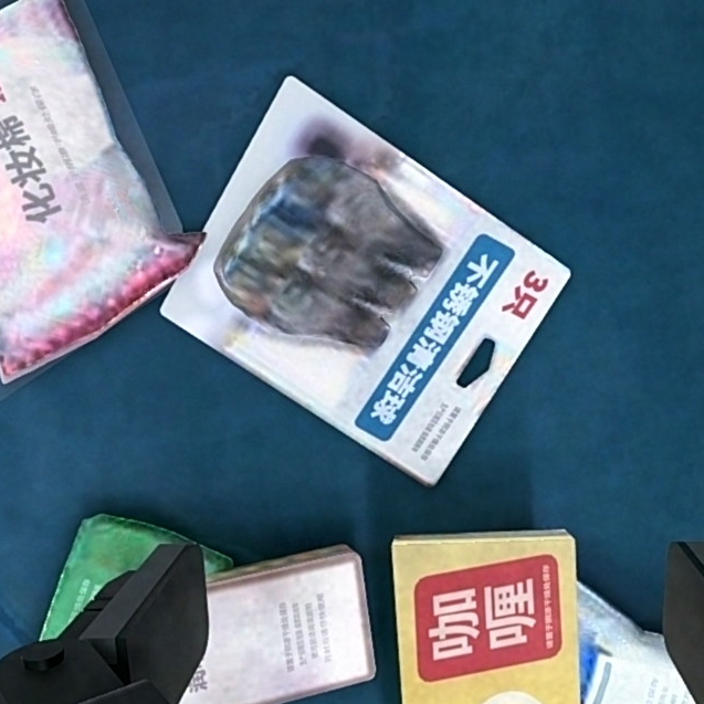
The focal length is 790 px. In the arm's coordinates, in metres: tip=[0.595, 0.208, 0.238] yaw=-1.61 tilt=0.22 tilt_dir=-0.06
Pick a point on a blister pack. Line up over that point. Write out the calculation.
Blister pack: pixel (314, 287)
Going straight down, the gripper lands at: (430, 470)
Offset right in the image: about -0.053 m
Offset up in the image: about 0.088 m
Image right, in the arm's axes = (cos(yaw), sin(yaw)) = (cos(-1.61), sin(-1.61)) = (-0.039, -0.999)
Image up, in the arm's axes = (-sin(yaw), cos(yaw)) = (0.999, -0.039)
Move = offset right * image right + offset up * image up = -0.053 * (-0.039, -0.999) + 0.088 * (0.999, -0.039) = (0.090, 0.050) m
New position = tip + move = (0.595, 0.208) + (0.090, 0.050) = (0.685, 0.258) m
Length of the move = sqrt(0.090^2 + 0.050^2) = 0.103 m
Lined up to begin with (within 0.02 m)? 0.103 >= 0.02, so no
